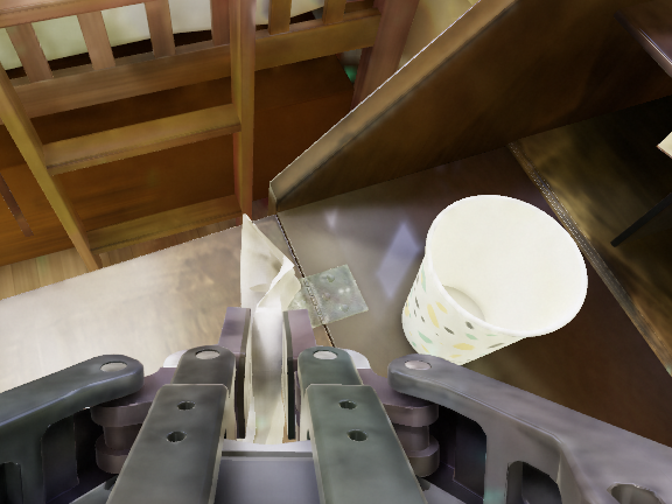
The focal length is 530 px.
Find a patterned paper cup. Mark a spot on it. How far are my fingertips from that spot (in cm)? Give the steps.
Where the fingertips would meet: at (266, 340), depth ~ 15.8 cm
Patterned paper cup: at (480, 292), depth ~ 38.7 cm
Forward = object depth - fingertip depth = 38.7 - 15.8 = 22.9 cm
Right of the fingertips ~ 15.5 cm
Down from the fingertips ~ 0.3 cm
Distance = sqrt(forward**2 + right**2 + down**2) = sqrt(22.9**2 + 15.5**2 + 0.3**2) = 27.7 cm
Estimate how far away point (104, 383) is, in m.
0.100
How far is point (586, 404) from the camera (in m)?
0.369
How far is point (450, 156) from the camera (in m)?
0.458
